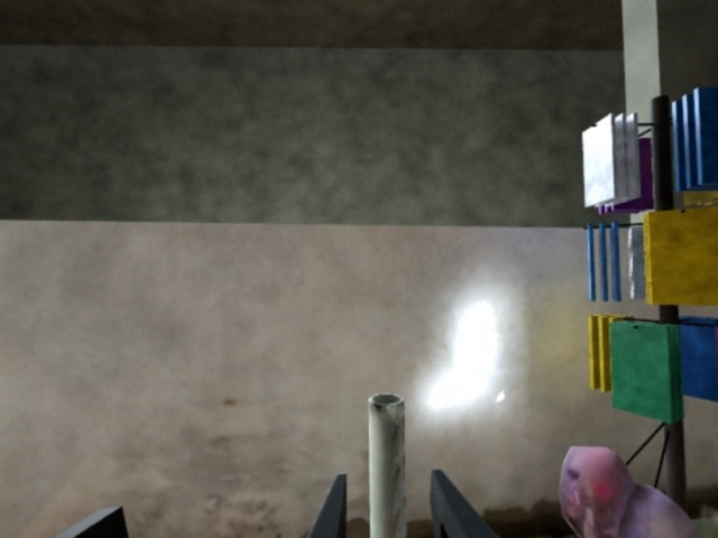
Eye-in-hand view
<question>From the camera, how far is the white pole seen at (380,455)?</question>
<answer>142 mm</answer>
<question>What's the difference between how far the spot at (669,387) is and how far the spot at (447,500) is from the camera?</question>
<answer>461 mm</answer>
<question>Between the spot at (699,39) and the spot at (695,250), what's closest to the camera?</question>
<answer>the spot at (695,250)</answer>
